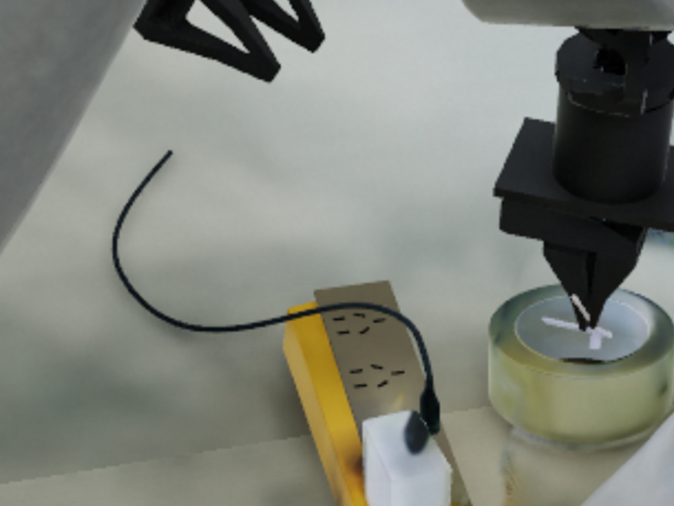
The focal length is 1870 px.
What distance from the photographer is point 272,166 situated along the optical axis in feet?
4.10

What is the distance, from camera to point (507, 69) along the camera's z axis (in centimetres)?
134.3

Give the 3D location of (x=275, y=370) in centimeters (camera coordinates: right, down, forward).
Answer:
(-3.6, 6.8, 109.1)

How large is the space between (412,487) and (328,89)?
1.585ft

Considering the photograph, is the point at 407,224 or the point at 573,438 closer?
the point at 573,438

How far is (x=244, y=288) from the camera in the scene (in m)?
1.15

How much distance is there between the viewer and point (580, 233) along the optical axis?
0.93m

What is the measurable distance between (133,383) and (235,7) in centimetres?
23.7

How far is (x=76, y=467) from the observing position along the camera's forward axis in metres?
1.03

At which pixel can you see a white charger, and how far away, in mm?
(409,502), 902 mm

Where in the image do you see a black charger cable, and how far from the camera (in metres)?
(429, 412), 0.922 metres

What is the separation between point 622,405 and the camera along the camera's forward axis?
1008 mm

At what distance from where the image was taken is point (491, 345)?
1.04m

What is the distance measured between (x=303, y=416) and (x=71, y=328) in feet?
0.52

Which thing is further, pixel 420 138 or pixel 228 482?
pixel 420 138

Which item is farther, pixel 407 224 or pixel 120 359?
pixel 407 224

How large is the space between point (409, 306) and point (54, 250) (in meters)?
0.23

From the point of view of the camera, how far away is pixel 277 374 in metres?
1.09

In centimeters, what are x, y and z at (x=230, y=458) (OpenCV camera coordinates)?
(-5.7, 11.1, 102.2)
